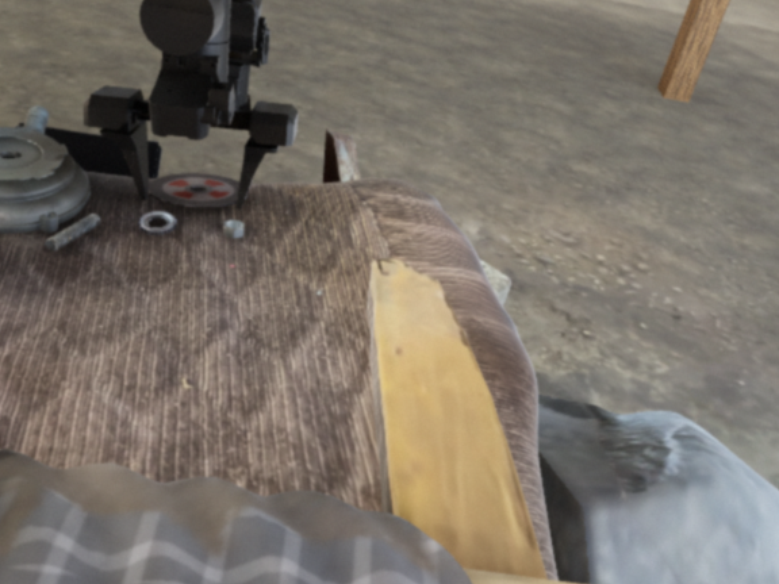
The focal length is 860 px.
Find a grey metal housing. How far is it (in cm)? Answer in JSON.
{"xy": [4, 211], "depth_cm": 74.3}
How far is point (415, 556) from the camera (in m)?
0.37
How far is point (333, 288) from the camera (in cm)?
74.4
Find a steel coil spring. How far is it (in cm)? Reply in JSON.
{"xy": [66, 237], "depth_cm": 74.5}
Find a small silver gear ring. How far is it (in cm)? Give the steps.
Location: (169, 222)
Opposite edges: (138, 223), (176, 223)
Span in the image = 176 - 138 = 38 px
True span ~ 3.5 cm
Depth = focal length * true span / span in the image = 860 * 3.5 / 38 = 79.2 cm
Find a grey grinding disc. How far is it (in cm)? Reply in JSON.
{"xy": [173, 185], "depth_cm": 86.1}
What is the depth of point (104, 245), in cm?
76.5
